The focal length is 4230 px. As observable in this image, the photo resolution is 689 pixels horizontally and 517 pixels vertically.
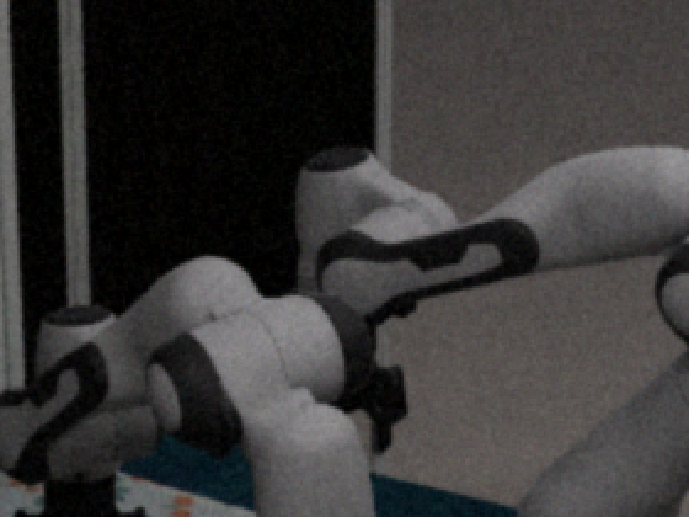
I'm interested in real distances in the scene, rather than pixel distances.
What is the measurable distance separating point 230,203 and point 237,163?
0.06 meters

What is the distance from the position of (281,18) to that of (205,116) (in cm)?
17.3

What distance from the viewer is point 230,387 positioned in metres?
3.86

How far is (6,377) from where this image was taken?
5282mm

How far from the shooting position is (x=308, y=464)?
3.84 meters

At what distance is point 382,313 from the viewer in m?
4.28

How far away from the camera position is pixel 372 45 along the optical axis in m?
5.93

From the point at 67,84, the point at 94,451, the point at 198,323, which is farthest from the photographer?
the point at 67,84

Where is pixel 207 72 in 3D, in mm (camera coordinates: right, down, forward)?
(-185, -252, 5756)

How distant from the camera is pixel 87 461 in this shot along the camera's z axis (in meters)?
4.24

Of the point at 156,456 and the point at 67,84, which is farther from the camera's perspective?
the point at 67,84

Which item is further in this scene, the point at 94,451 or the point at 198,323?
the point at 94,451

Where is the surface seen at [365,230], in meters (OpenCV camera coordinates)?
(0.021, -0.029, 4.292)

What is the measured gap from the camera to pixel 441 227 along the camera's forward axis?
434.0 cm

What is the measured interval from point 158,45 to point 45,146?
0.955 ft

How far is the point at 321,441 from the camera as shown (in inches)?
151.18

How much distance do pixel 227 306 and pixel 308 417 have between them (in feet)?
0.53

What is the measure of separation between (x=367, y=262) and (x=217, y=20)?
5.008ft

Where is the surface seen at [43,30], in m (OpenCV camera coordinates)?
(-0.385, -0.291, 5.422)

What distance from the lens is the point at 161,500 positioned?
4991 mm

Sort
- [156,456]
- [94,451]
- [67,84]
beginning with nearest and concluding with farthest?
[94,451]
[156,456]
[67,84]

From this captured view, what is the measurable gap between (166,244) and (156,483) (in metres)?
0.84
